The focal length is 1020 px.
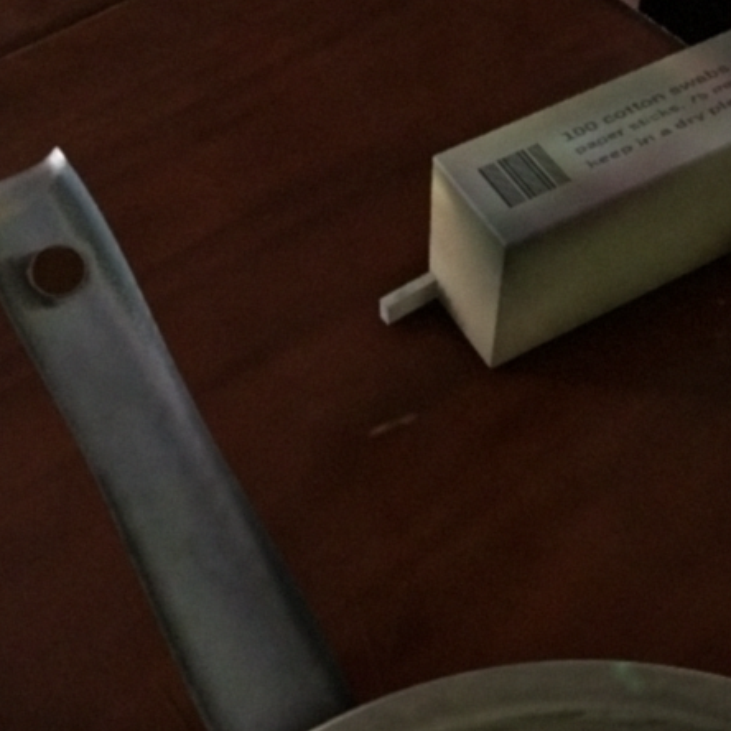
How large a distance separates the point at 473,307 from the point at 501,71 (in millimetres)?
124

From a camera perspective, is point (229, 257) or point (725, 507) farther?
point (229, 257)

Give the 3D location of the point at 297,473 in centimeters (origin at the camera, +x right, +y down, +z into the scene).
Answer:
(-1.9, 3.1, 28.8)

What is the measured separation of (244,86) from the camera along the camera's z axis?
378 millimetres

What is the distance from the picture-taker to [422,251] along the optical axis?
332 millimetres

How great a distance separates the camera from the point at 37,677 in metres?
0.258

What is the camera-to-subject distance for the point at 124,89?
1.244 ft

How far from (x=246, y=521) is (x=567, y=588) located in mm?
113

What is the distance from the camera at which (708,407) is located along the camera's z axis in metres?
0.296

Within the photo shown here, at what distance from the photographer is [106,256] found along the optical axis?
8.20 inches

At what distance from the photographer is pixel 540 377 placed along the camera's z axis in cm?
30.3

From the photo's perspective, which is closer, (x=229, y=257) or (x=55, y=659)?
(x=55, y=659)

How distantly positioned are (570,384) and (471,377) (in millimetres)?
29

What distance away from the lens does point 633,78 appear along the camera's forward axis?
11.45 inches

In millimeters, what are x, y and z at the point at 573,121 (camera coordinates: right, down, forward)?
(57, -67, 282)

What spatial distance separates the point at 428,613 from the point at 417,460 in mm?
46
